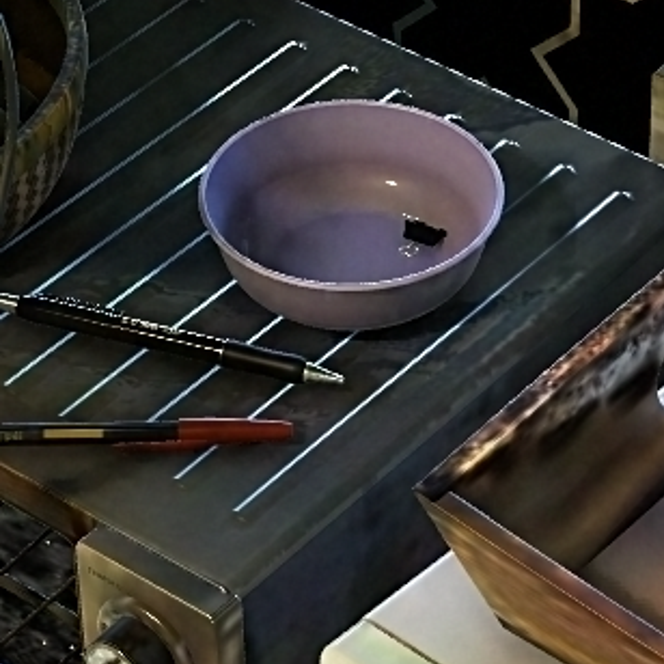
How wide does the lilac bowl measure? [feet] Tell me briefly.
0.4 ft, roughly.
How far does the lilac bowl lie from the point of view of this shot? [feet] Tell me briefly.
It's roughly 4.6 ft from the lens.
What is the direct line distance between the small binder clip near (415, 229) and the pen near (149, 333)? [feet] Tell me briefly.
That's roughly 0.4 ft.
Guess how far the pen near (149, 333) is from the lens. [feet] Tell me briefly.
Its depth is about 4.4 ft.
